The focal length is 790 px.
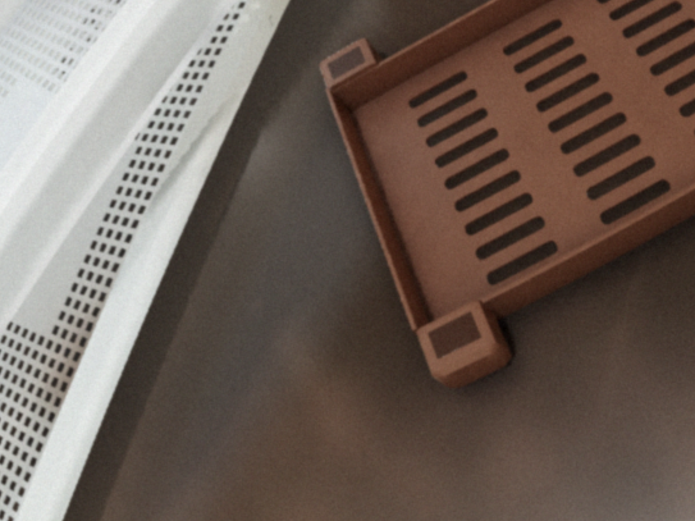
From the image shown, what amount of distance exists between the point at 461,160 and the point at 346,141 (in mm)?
63

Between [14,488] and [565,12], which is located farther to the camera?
[14,488]

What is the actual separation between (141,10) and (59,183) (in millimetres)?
96

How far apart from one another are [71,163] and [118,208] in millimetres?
156

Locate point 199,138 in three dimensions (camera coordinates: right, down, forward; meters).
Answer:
(-0.088, -0.070, 0.457)

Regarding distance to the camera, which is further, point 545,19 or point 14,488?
point 14,488

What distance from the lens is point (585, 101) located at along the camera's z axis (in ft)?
1.30

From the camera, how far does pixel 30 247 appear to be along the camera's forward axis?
379mm

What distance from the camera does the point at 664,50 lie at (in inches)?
15.20

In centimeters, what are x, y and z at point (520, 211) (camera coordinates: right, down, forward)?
(8.6, -2.4, 39.0)

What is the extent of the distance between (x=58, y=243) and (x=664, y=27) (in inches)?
14.10

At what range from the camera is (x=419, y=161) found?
0.43 meters

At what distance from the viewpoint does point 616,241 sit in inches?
13.61

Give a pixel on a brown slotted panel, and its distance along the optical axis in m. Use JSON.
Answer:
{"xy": [440, 306], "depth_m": 0.390}

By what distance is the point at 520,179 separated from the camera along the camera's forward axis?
0.40 metres

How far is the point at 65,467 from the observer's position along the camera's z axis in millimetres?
404

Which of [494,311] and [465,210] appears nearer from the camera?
[494,311]

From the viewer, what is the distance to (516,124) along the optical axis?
0.41 m
